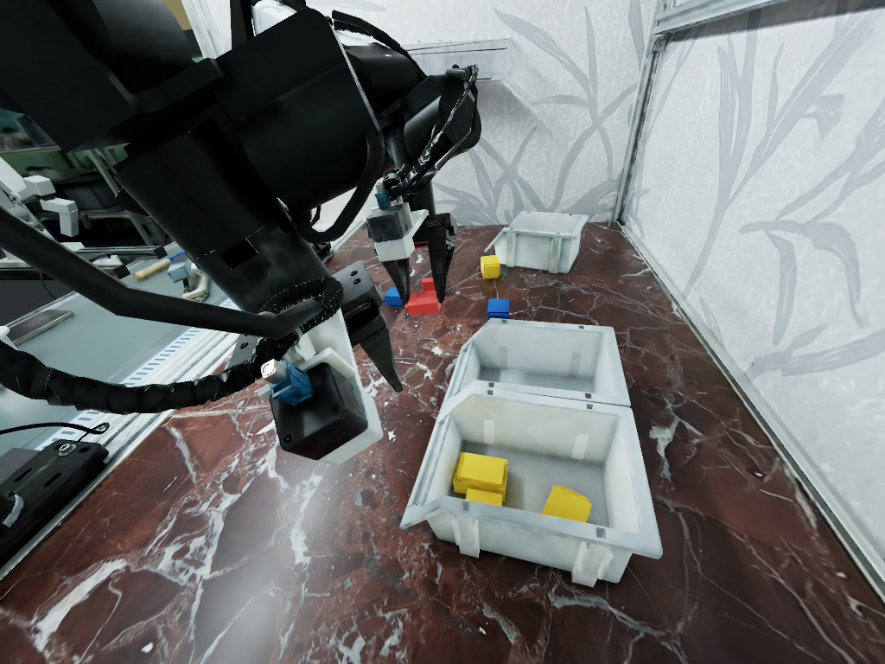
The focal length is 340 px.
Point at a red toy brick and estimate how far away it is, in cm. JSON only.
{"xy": [424, 303], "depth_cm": 41.9}
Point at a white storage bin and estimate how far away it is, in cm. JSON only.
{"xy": [532, 354], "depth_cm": 43.0}
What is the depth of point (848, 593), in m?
0.24
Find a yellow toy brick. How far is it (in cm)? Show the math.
Position in the image: (467, 475)
Edges: (455, 470), (506, 480)
Span in the image = √((506 - 455)² + (480 - 470)²) = 52 px
Physical span ≈ 4.7 cm
Depth = focal length · physical span / span in the image = 340 · 4.7 / 52 = 30.7 cm
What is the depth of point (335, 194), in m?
0.18
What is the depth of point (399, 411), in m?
0.42
